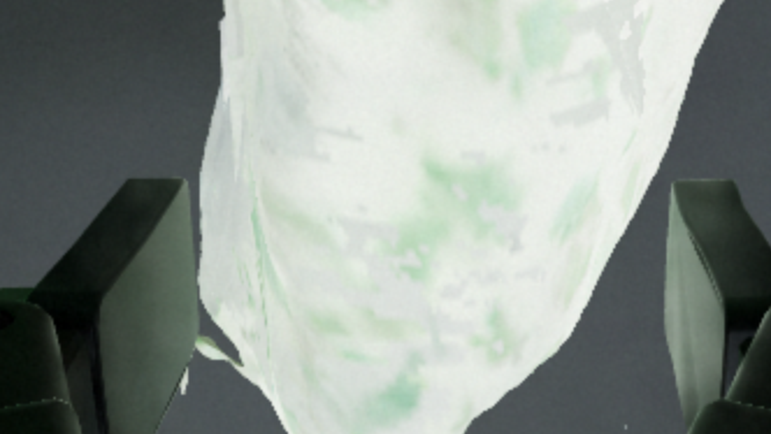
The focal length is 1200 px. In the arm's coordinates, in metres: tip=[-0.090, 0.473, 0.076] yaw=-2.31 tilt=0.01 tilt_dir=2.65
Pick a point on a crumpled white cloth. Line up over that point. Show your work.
Crumpled white cloth: pixel (440, 128)
Spot straight below the gripper: (444, 173)
Error right in the image ≈ 0.000 m
Error up in the image ≈ 0.007 m
Image right, in the arm's axes = (cos(yaw), sin(yaw)) = (cos(-2.31), sin(-2.31)) = (-0.674, -0.739)
Image up, in the arm's axes = (-sin(yaw), cos(yaw)) = (0.739, -0.674)
Move = error right × image right + error up × image up = 0.000 × (-0.674, -0.739) + 0.007 × (0.739, -0.674) = (0.005, -0.005) m
New position = tip + move = (-0.090, 0.473) + (0.005, -0.005) = (-0.085, 0.468) m
Distance to move = √(0.005² + (-0.005)²) = 0.007 m
Already lined up (within 0.02 m)? 0.007 < 0.02, so yes
